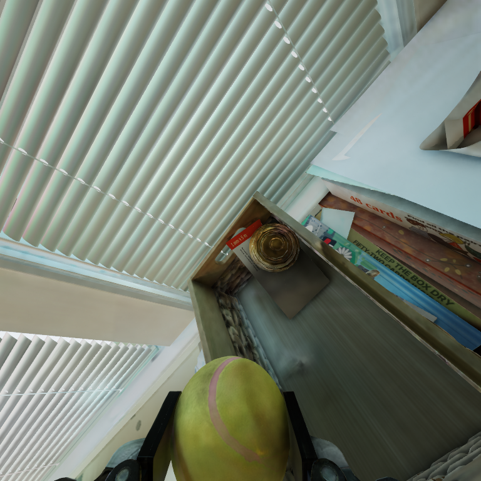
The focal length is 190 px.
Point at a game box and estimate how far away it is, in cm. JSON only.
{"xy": [400, 271], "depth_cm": 23.4}
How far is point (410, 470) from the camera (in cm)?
16.3
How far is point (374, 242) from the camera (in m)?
0.304
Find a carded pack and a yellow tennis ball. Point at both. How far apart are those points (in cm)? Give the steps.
Carded pack: at (288, 270), depth ≈ 28.5 cm
Yellow tennis ball: at (232, 398), depth ≈ 9.0 cm
Gap across the image ≈ 8.0 cm
Depth gap = 28.5 - 9.0 = 19.5 cm
Total distance = √(gap across the image² + depth gap²) = √(8.0² + 19.5²) = 21.1 cm
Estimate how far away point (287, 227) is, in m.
0.273
